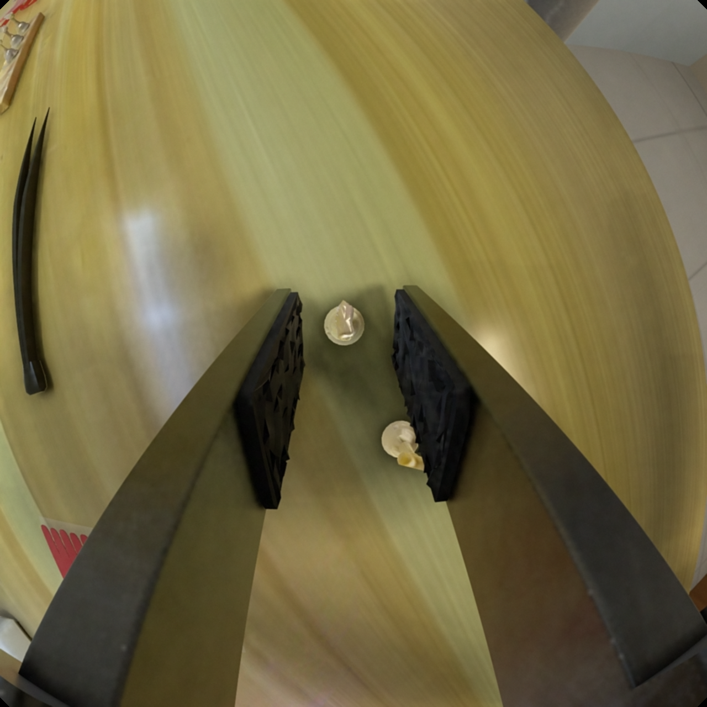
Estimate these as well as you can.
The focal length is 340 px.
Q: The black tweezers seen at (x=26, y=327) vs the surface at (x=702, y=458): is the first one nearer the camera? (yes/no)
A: yes
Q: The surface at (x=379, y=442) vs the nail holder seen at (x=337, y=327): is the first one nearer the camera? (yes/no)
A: no
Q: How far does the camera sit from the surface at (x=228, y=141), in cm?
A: The depth is 9.9 cm.
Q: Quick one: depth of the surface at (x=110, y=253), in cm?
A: About 10.0 cm from the camera.
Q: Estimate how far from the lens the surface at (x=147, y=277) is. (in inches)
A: Approximately 4.0 in.
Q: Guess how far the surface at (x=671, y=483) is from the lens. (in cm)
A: The depth is 11.4 cm.
